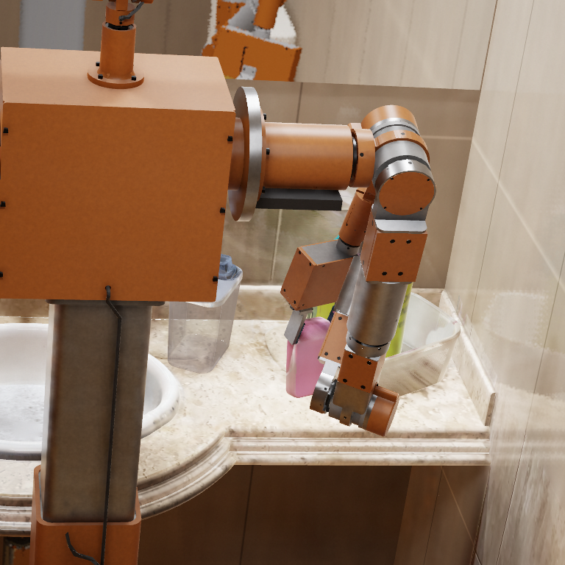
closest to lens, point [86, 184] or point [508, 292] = point [86, 184]
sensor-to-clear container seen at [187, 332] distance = 2.8 m
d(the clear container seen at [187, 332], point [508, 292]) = 0.5 m
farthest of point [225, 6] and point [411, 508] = point [411, 508]
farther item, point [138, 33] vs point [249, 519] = point [249, 519]
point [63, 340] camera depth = 2.1 m
